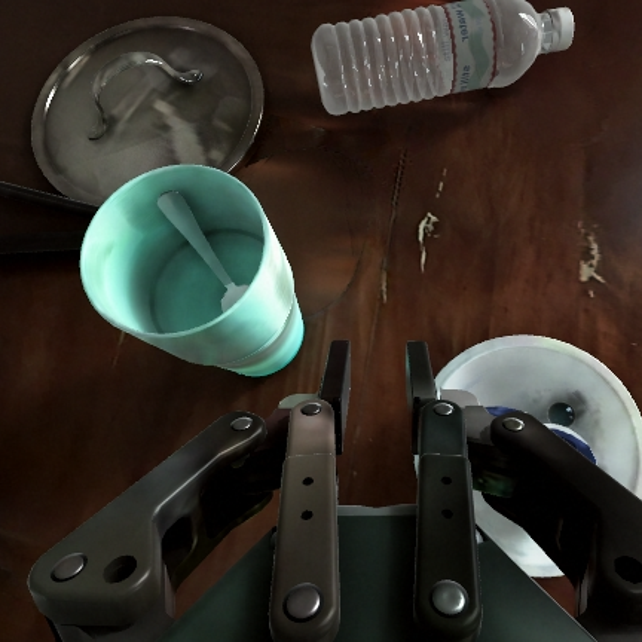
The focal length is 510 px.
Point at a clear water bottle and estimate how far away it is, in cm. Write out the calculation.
Pixel: (504, 36)
Edge pixels: (316, 72), (552, 31)
Size in pixels = √((552 - 316)² + (72 - 31)²) = 240 px
Actual size ≈ 18.1 cm
Depth = focal length · actual size / size in pixels = 510 · 18.1 / 240 = 38.5 cm
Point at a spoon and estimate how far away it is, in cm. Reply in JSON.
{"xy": [170, 202], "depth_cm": 25.7}
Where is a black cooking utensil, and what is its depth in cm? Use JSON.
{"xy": [11, 244], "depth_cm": 37.1}
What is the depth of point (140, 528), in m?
0.105
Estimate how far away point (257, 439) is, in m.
0.132
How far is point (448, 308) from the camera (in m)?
0.362
